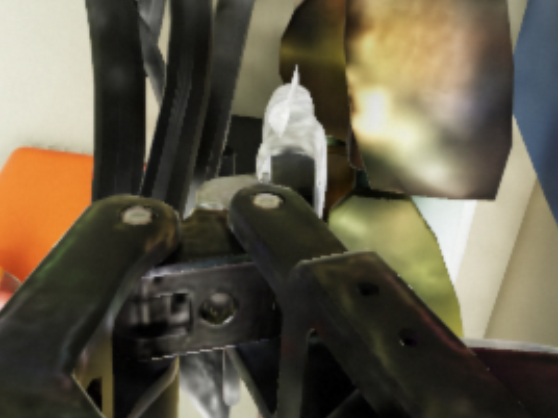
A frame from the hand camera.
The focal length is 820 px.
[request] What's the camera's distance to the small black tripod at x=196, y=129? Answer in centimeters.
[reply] 18.8
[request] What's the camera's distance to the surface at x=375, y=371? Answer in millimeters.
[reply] 85
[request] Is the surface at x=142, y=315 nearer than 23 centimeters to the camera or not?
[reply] Yes.
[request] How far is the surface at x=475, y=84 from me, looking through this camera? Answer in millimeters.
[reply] 223
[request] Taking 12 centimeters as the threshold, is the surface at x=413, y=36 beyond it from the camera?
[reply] Yes.
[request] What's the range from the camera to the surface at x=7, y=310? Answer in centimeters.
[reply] 9.7
